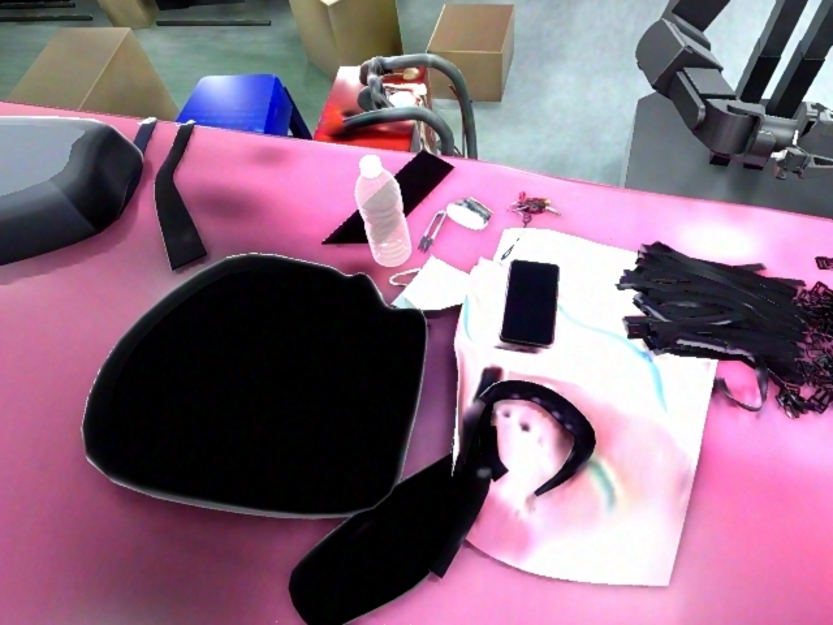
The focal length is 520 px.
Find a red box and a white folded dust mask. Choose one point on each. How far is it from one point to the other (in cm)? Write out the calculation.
Red box: at (366, 110), depth ~ 138.5 cm
White folded dust mask: at (441, 288), depth ~ 85.1 cm
Difference in the image plane ~ 52.5 cm
Depth difference = 138.5 - 85.1 = 53.4 cm
Distance = sqrt(difference in the image plane**2 + depth difference**2) = sqrt(52.5**2 + 53.4**2) = 74.9 cm
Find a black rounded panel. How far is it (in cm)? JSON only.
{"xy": [195, 426], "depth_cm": 71.5}
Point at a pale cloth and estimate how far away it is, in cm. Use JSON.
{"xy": [651, 488], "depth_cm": 66.5}
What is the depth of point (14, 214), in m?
0.96
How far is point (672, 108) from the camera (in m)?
1.75
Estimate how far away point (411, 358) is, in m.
0.74
